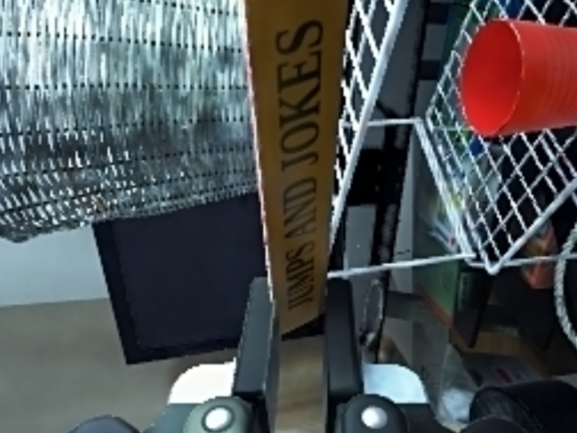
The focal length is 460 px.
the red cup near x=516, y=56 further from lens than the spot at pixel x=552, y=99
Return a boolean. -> True
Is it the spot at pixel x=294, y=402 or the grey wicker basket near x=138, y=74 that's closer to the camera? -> grey wicker basket near x=138, y=74
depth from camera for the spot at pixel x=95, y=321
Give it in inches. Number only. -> 58.8
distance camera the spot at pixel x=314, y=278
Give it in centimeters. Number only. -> 11.1
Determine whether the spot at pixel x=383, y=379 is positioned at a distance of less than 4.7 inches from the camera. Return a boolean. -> True
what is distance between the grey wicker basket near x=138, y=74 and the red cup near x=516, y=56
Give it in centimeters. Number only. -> 28.0
